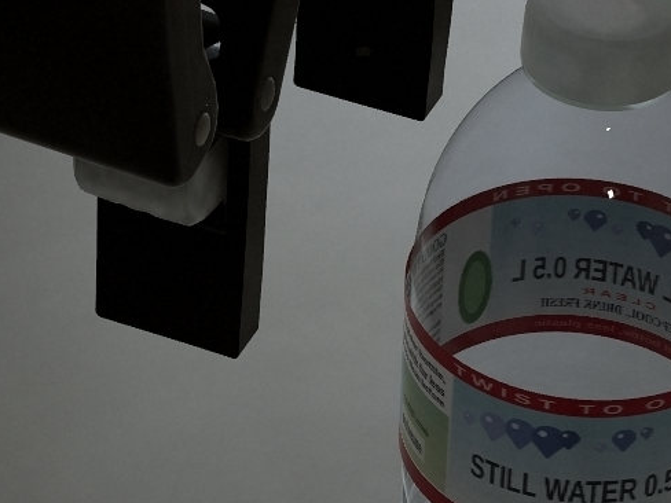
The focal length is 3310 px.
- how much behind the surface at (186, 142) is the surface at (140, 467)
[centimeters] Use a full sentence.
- The additional distance from the camera to the surface at (140, 467), beyond the surface at (186, 142), is 36.5 centimetres.
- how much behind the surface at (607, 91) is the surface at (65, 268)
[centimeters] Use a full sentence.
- The additional distance from the camera to the surface at (65, 268), beyond the surface at (607, 91), is 26.0 centimetres.
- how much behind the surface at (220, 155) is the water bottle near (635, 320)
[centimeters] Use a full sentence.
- The additional distance from the camera to the water bottle near (635, 320), beyond the surface at (220, 155), is 14.6 centimetres.
